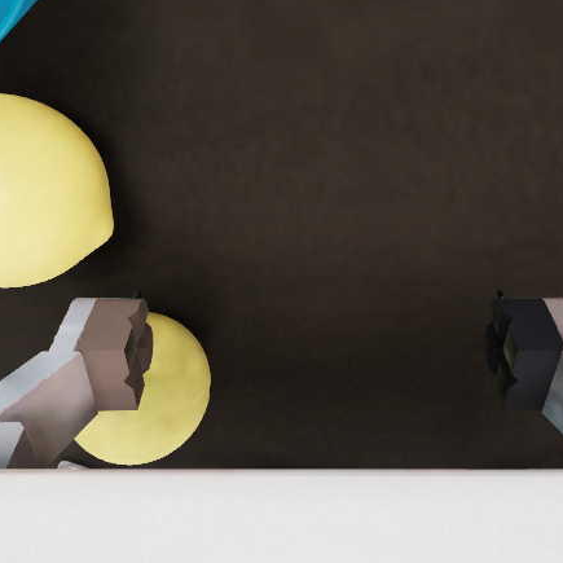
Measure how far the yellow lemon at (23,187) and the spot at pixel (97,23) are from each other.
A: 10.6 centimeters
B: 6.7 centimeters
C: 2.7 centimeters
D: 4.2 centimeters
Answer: B
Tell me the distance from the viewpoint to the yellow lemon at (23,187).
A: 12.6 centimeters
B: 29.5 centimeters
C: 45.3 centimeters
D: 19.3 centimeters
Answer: D
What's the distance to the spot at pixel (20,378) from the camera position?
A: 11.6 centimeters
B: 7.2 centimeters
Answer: A
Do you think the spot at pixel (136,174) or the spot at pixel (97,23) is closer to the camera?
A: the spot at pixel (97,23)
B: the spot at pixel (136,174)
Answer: A
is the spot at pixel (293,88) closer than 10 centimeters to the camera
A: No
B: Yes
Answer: A
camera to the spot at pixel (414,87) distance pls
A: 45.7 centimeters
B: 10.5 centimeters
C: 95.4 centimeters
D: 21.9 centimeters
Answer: D
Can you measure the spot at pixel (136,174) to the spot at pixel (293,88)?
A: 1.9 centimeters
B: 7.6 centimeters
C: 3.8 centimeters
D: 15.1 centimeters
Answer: B
